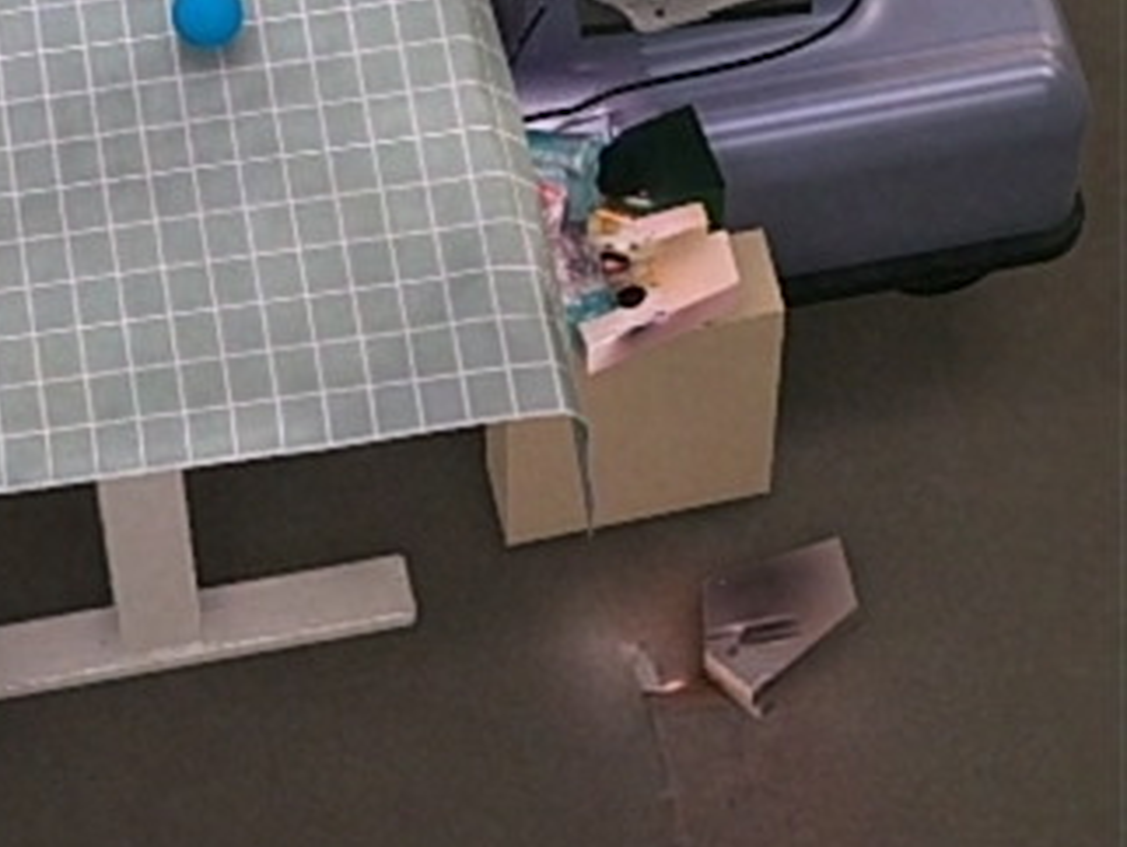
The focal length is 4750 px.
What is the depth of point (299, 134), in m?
4.125
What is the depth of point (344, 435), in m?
3.967
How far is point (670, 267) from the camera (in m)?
4.399
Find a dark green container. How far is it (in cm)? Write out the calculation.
Pixel: (649, 159)
Endpoints: (599, 158), (720, 171)
Size in pixels = sqrt((720 - 599)^2 + (171 - 158)^2) = 122 px
Real size ≈ 11.2 cm
Depth = focal length * real size / size in pixels = 4750 * 11.2 / 122 = 436.1 cm
